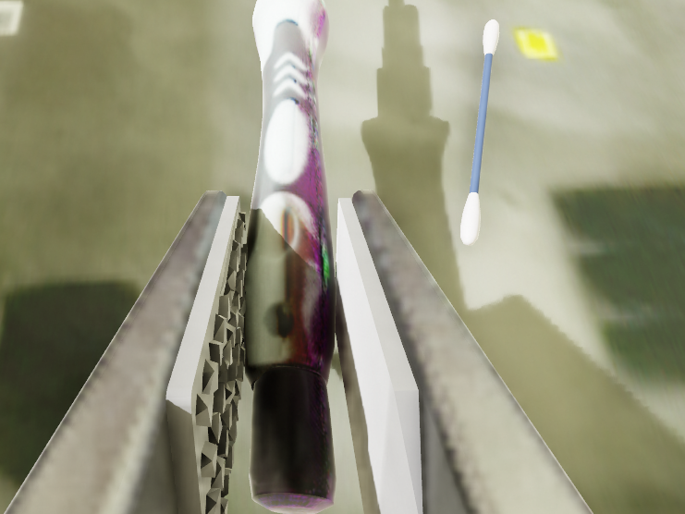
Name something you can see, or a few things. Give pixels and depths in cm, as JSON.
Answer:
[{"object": "blue cotton swab", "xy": [471, 211], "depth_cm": 13.4}]

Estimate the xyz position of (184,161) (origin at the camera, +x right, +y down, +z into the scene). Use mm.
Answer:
(-42, -26, 137)

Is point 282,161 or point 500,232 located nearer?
point 282,161

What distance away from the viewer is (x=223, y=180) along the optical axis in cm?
13.5

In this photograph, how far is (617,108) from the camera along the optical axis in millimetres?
160

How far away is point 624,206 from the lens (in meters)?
0.145

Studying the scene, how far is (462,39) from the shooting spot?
165 mm

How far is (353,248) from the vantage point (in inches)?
2.68

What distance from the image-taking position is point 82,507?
0.099ft

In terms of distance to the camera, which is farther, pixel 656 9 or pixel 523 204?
pixel 656 9

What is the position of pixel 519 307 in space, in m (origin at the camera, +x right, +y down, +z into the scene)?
(0.042, 0.012, 0.129)

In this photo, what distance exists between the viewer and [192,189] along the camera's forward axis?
0.133 m

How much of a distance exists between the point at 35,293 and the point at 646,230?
6.03 inches

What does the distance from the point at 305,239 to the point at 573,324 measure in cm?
7.7

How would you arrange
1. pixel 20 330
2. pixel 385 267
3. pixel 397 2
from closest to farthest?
pixel 385 267
pixel 20 330
pixel 397 2

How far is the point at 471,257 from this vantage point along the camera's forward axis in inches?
5.26

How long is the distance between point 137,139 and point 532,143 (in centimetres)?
10.9

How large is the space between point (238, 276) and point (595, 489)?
0.090 m
